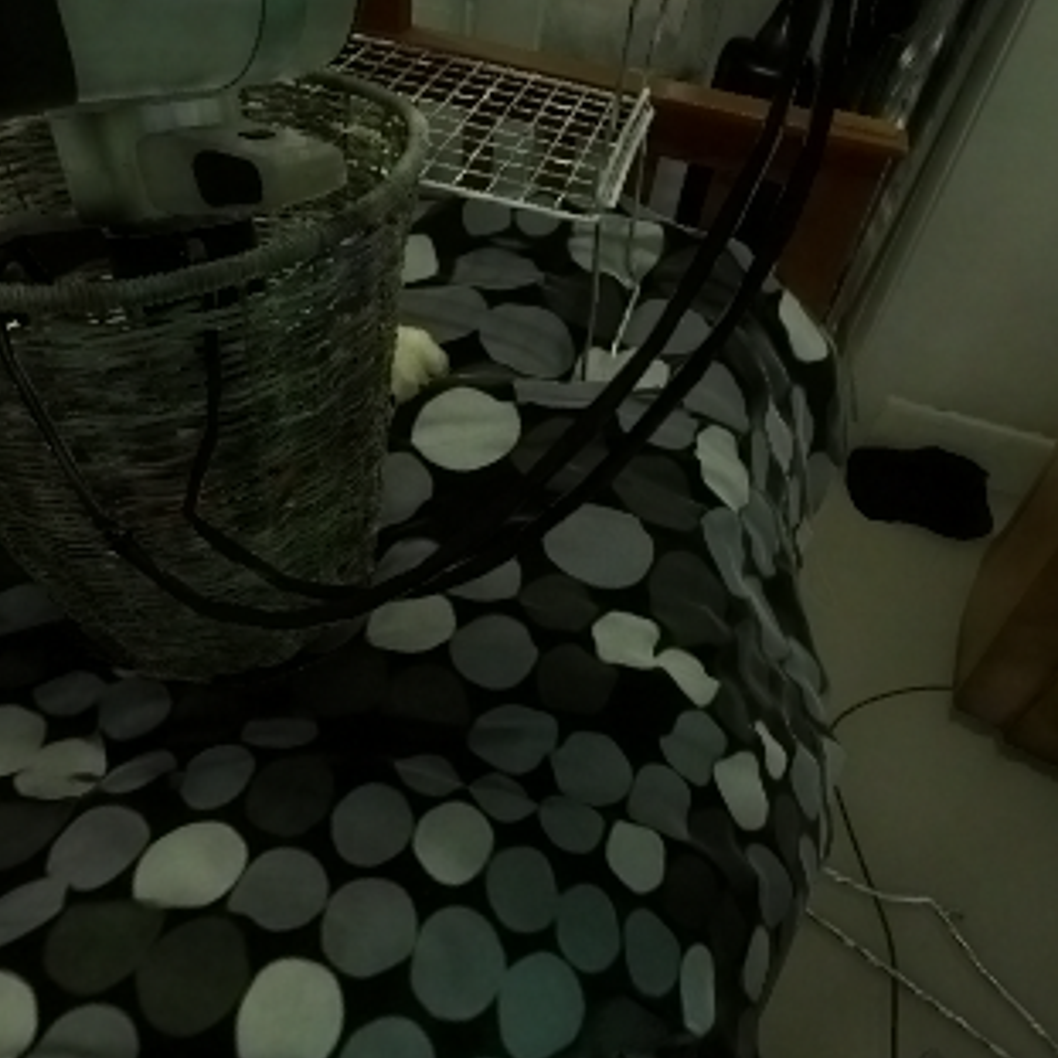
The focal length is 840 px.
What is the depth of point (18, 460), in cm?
34.1
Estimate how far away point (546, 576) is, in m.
0.562
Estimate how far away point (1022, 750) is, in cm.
140.5
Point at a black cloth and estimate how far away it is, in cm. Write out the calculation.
Position in the image: (927, 498)
Endpoints: (847, 470), (985, 502)
Apparent size = sqrt((985 - 847)**2 + (502 - 470)**2) = 142 px
Actual size ~ 30.2 cm
Distance = focal length * actual size / apparent size = 840 * 30.2 / 142 = 178.6 cm
